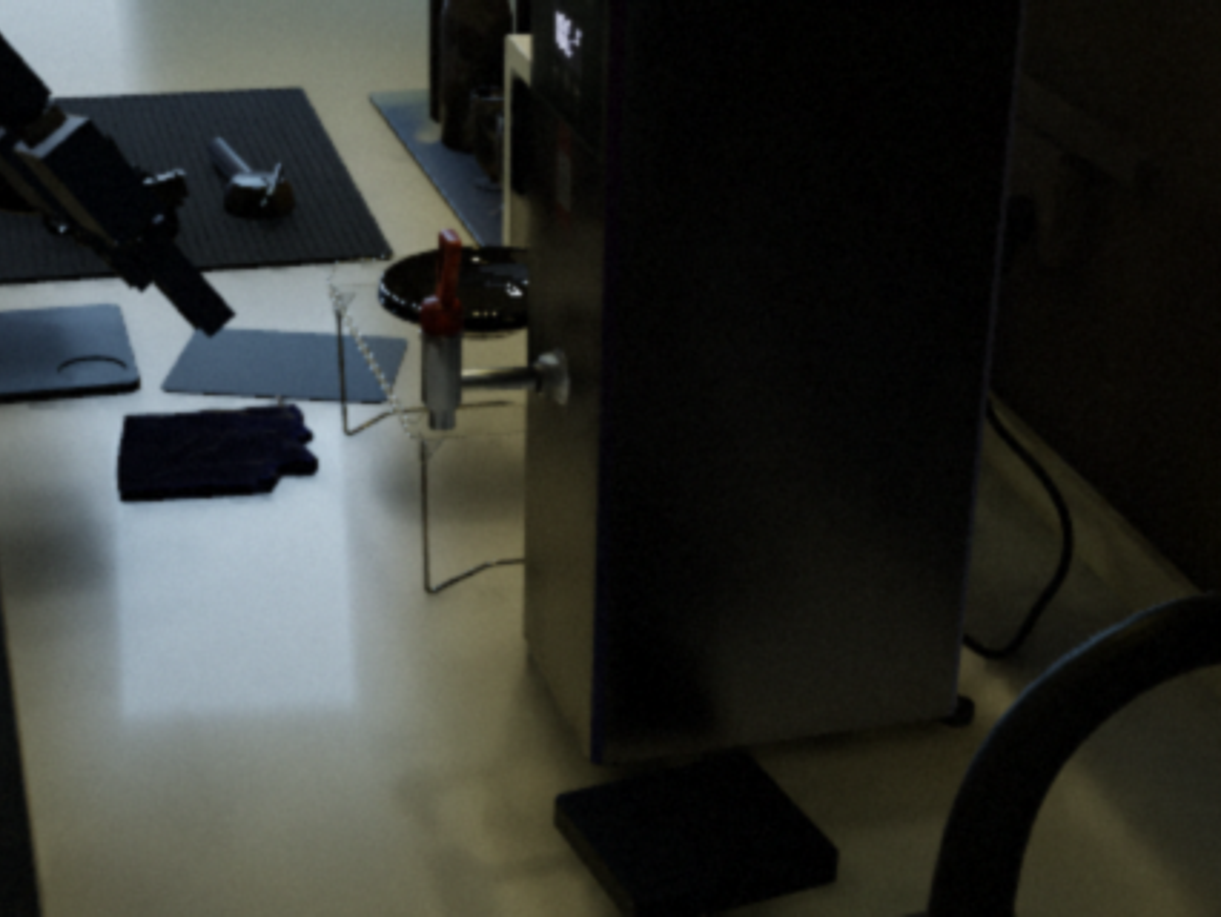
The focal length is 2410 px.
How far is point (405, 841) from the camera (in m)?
1.492
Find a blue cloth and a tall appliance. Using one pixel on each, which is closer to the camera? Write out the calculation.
Blue cloth: pixel (224, 465), depth ~ 193.8 cm
Tall appliance: pixel (706, 608), depth ~ 154.0 cm
Depths: 154.0 < 193.8
Closer: tall appliance
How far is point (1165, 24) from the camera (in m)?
1.704
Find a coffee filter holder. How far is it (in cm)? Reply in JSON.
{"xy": [265, 190], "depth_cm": 248.7}
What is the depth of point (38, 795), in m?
1.522
